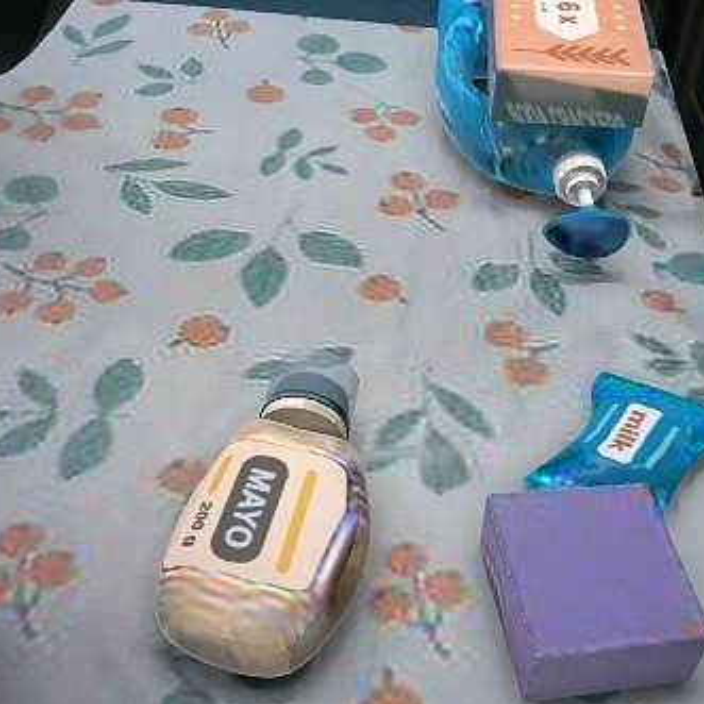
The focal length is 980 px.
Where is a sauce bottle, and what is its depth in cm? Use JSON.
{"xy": [249, 607], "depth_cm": 38.0}
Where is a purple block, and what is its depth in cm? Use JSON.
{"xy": [611, 594], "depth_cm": 39.8}
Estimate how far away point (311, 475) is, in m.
0.42
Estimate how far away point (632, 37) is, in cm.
59.9
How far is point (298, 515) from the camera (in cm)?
41.0
